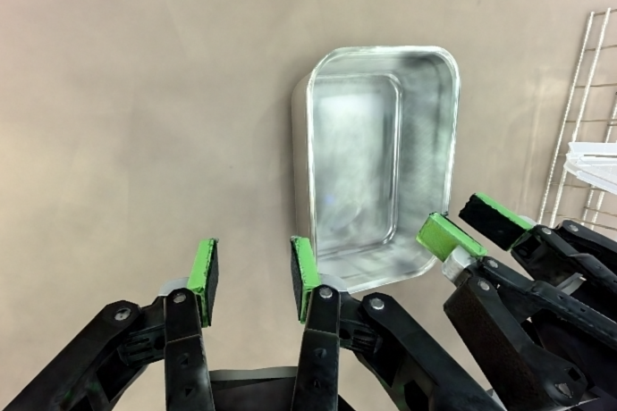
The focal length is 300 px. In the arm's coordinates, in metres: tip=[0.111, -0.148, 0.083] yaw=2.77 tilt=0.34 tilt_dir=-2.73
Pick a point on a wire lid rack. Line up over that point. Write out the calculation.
Wire lid rack: at (556, 154)
Spot straight below the gripper: (224, 205)
Gap right in the picture ≈ 0.398 m
Gap up in the picture ≈ 0.037 m
Picture right, in the arm's axes = (cos(yaw), sin(yaw)) = (cos(2.77), sin(2.77)) = (-0.932, 0.363)
Picture up, in the arm's axes = (-sin(yaw), cos(yaw)) = (-0.363, -0.932)
Move = gap right × picture right + gap up × picture up = 0.398 × (-0.932, 0.363) + 0.037 × (-0.363, -0.932) = (-0.384, 0.110) m
Target = tip + move = (0.111, -0.148) + (-0.384, 0.110) = (-0.273, -0.038) m
Distance to move = √((-0.384)² + 0.110²) = 0.399 m
Lined up before moving (within 0.02 m)? 0.399 ≥ 0.02, so no
